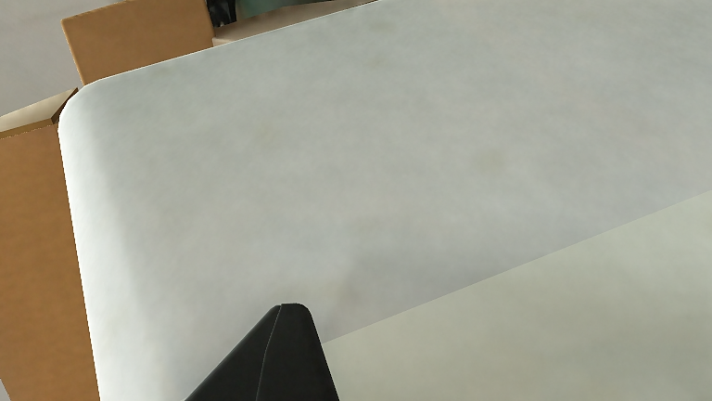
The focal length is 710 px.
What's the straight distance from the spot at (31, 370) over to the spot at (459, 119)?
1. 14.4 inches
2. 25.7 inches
1.
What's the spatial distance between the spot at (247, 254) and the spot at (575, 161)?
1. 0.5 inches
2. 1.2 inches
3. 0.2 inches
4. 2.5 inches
4.
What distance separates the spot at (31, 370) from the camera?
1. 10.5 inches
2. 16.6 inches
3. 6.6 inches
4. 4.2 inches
2.
